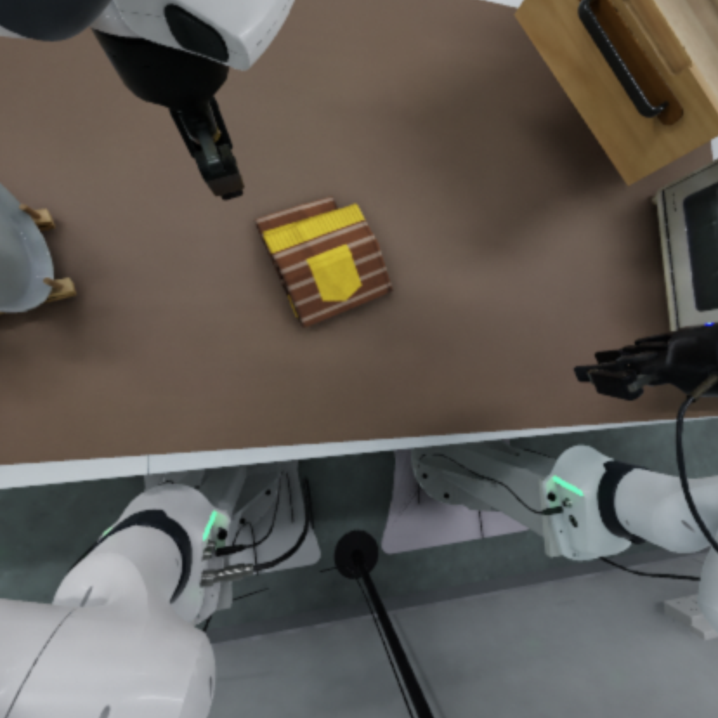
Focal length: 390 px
> Does the wooden drawer cabinet at (x=685, y=28) fall at a range of less than 40 cm from the camera?
[A] Yes
[B] No
[B]
> depth from camera for the brown striped cloth at (x=307, y=259)
[A] 27.3 cm
[B] 57.6 cm
[B]
> is point (x=130, y=713) more distant from the lens than point (x=208, y=564)
[A] No
[B] Yes
[A]
> Point (x=130, y=713) from the brown striped cloth at (x=307, y=259), distance?
[A] 24.5 cm
[B] 48.9 cm
[C] 12.3 cm
[B]
